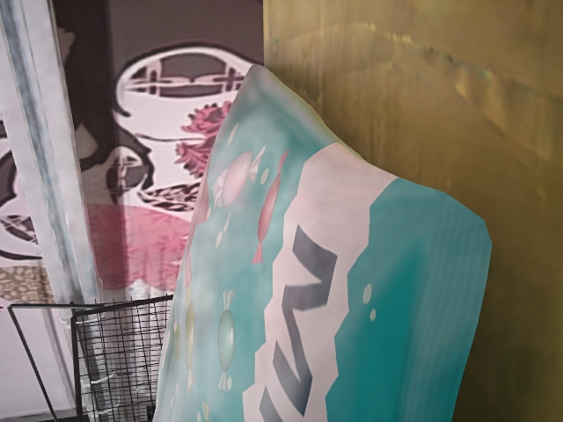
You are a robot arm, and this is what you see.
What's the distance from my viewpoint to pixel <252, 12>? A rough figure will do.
41 cm
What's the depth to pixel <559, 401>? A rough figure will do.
8 cm
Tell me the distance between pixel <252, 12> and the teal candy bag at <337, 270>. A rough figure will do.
34 cm
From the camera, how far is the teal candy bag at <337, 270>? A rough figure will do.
9 cm
